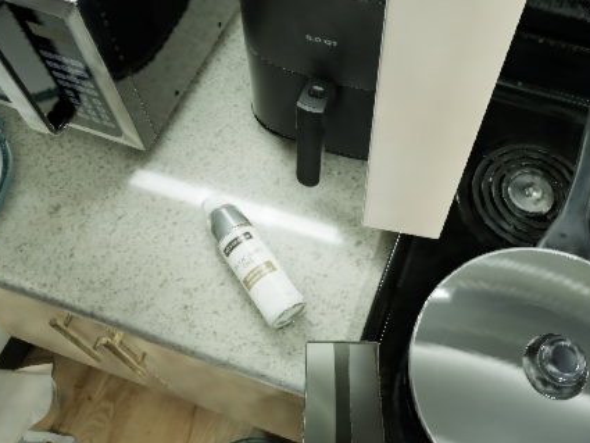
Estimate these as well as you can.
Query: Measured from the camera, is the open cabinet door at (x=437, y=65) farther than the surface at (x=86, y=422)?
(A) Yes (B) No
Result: B
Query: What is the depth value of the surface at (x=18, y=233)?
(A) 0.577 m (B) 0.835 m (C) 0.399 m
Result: B
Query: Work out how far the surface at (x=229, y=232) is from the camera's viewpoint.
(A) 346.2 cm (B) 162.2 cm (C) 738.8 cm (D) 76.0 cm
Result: D
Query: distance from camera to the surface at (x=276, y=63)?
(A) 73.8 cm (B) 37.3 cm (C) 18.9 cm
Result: A
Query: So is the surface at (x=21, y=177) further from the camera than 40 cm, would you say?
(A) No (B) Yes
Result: B
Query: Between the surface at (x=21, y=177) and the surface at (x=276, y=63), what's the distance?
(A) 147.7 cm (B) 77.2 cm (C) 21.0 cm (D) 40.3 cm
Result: D
